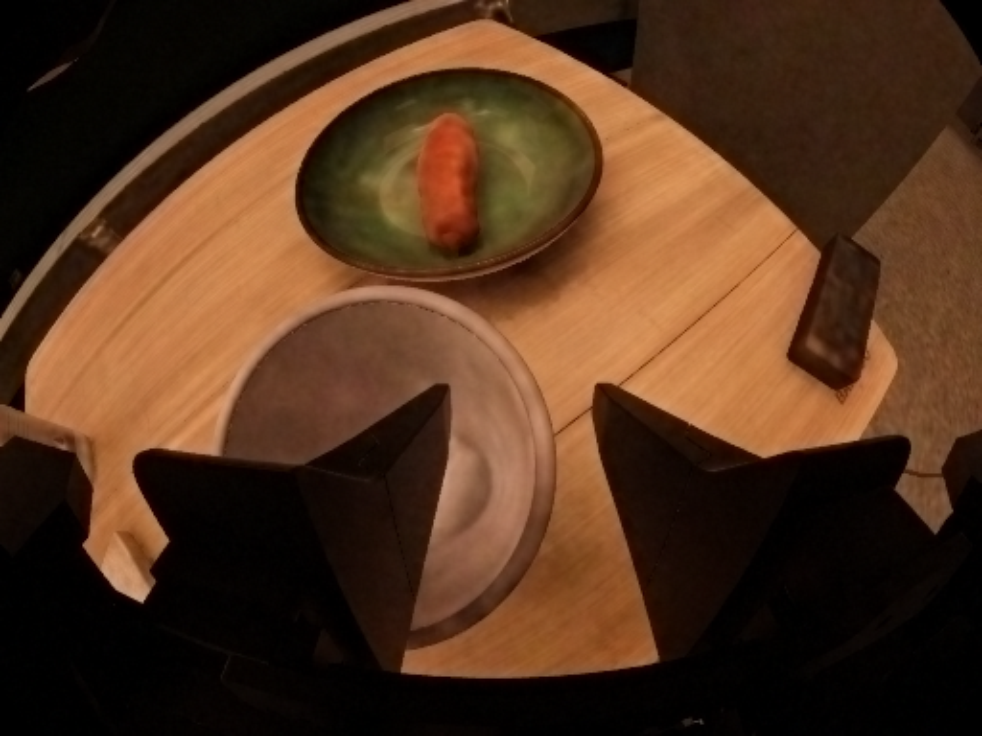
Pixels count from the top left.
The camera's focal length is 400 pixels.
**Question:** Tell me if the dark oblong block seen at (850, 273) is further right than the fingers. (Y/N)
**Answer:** Y

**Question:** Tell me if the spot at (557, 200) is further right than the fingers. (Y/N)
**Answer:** Y

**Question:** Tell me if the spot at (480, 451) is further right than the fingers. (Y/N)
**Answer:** N

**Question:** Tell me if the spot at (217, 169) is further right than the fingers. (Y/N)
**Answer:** N

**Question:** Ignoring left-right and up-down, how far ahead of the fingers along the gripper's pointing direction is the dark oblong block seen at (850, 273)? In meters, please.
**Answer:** 0.119 meters

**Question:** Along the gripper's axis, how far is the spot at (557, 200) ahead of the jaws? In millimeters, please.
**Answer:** 170 millimeters

